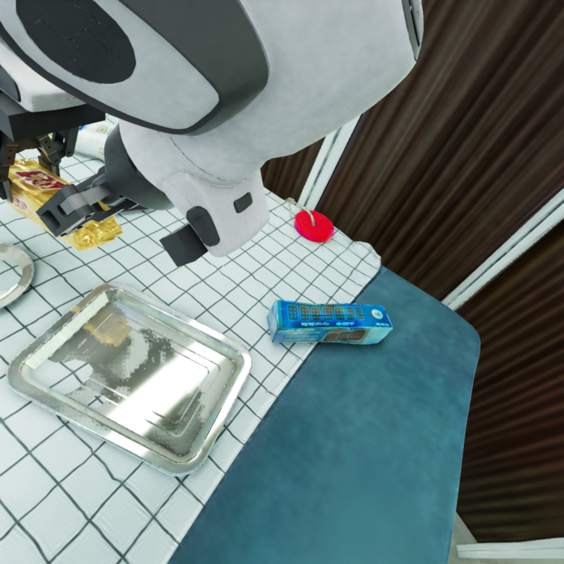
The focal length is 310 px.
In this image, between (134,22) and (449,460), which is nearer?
(134,22)

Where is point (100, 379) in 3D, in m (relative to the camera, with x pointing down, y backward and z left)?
(0.120, -0.385, 0.223)

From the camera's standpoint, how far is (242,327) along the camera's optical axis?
1.625 feet

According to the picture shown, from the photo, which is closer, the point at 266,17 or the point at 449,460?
the point at 266,17

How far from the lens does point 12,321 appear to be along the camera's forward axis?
399mm

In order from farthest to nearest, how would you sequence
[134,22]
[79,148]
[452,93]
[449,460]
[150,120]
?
[79,148], [452,93], [449,460], [150,120], [134,22]

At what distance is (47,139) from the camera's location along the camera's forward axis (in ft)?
1.185

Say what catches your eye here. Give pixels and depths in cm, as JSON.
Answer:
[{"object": "plate", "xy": [13, 294], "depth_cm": 41.3}, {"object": "red round disc", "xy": [315, 223], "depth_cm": 69.5}, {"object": "blue snack box", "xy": [297, 318], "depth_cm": 48.0}, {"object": "tray", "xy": [109, 326], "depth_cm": 43.0}]

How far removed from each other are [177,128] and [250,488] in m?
0.381

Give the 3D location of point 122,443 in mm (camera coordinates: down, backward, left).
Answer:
(174, -338, 172)

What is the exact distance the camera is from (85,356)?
39.7cm

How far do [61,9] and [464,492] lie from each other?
4.426 ft

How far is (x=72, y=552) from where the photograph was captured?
0.949 ft

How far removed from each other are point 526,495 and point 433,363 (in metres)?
0.653

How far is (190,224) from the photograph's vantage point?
0.237 metres

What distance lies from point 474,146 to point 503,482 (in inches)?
36.34

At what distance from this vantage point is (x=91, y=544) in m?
0.296

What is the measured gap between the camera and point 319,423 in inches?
17.15
